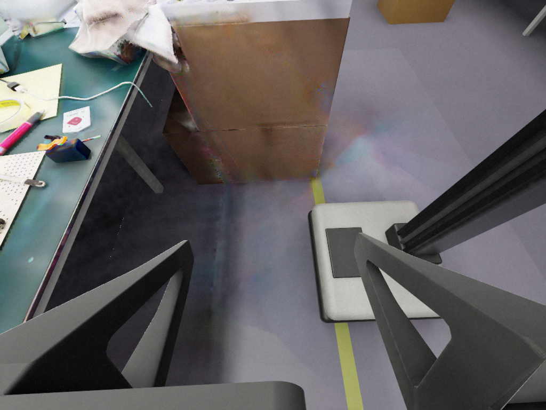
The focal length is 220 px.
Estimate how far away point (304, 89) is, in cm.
74.4
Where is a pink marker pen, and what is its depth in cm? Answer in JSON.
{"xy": [18, 133], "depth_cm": 41.9}
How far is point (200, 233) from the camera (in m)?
1.12
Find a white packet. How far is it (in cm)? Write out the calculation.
Pixel: (75, 125)
Endpoints: (63, 120), (91, 118)
Apparent span = √((91 − 63)² + (120 − 118)²) = 28 px
True span ≈ 5.4 cm
Distance = focal length × true span ÷ apparent span = 220 × 5.4 ÷ 28 = 42.4 cm
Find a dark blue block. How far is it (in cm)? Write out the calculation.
Pixel: (75, 147)
Endpoints: (68, 139), (69, 161)
Apparent span = √((69 − 68)² + (161 − 139)²) = 22 px
True span ≈ 3.8 cm
Distance = focal length × true span ÷ apparent span = 220 × 3.8 ÷ 22 = 38.0 cm
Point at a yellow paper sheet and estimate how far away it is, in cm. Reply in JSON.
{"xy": [41, 88], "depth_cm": 50.4}
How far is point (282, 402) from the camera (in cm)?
3.6
